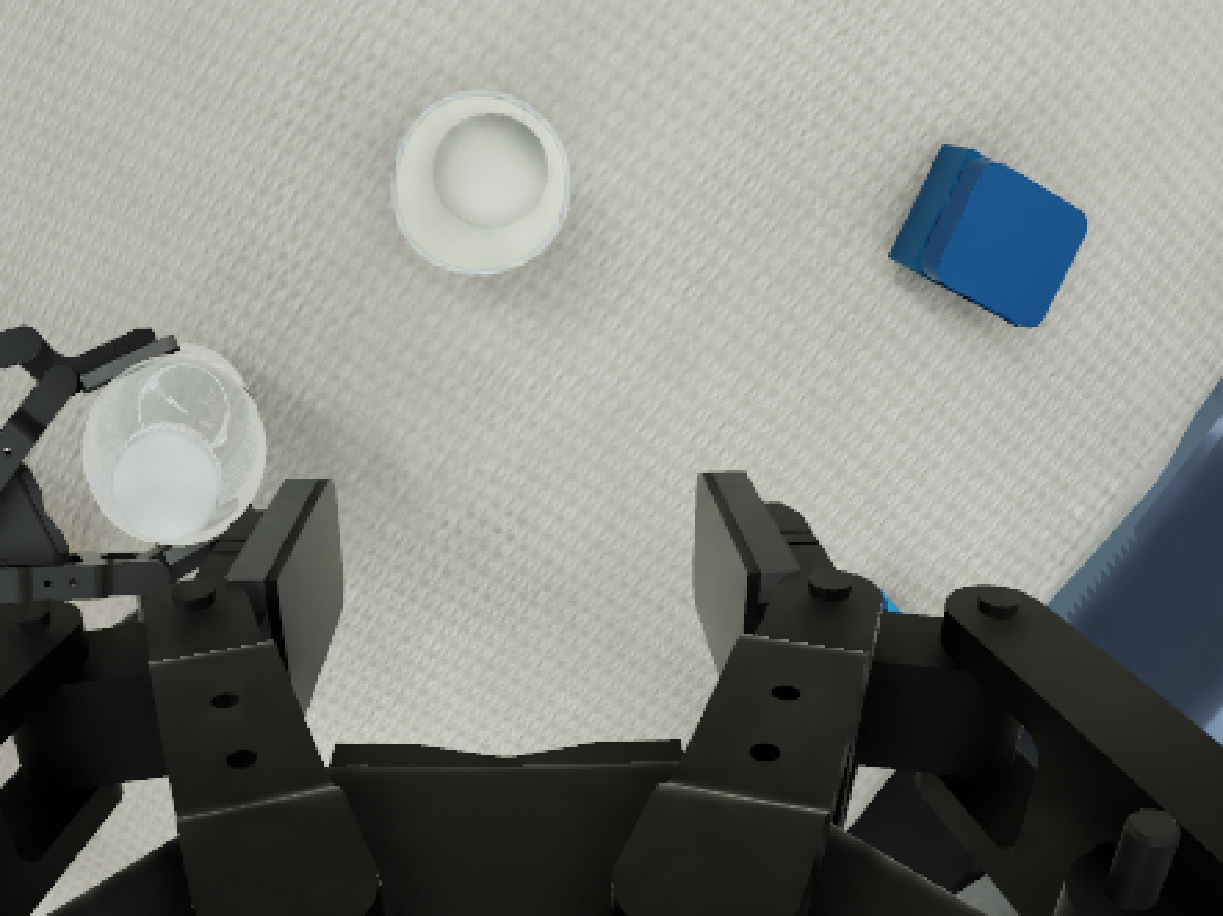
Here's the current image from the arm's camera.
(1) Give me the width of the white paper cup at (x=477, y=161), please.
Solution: 7cm
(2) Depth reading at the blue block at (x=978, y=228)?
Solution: 43cm
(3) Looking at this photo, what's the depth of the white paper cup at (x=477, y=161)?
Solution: 47cm
